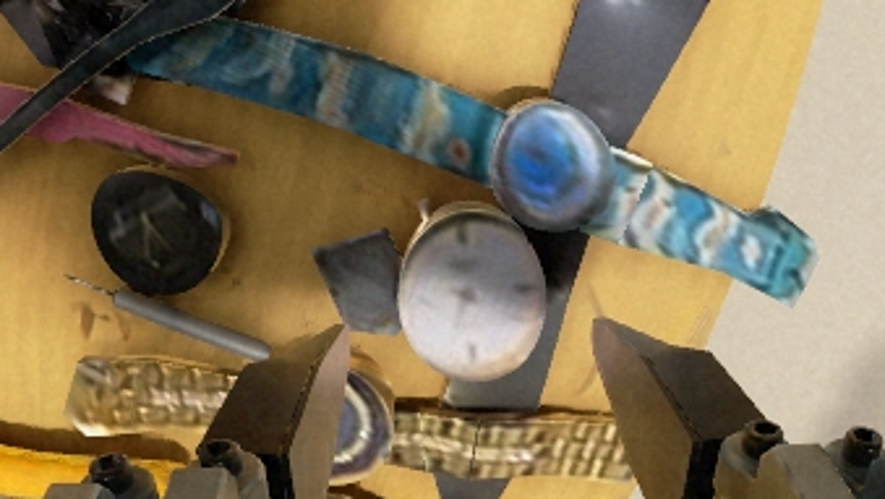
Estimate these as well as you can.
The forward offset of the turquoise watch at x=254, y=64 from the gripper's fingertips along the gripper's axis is 1.9 centimeters.
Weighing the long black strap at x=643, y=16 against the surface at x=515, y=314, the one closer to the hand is the surface at x=515, y=314.
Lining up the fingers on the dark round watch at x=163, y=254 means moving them 7.3 centimeters left and 1.1 centimeters up.
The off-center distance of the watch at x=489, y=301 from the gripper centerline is 0.5 centimeters right.
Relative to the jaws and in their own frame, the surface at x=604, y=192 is 2.9 centimeters right, 2.8 centimeters up and 1.1 centimeters forward.
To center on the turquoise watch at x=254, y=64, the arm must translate left.
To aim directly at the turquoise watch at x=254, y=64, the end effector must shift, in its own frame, up.
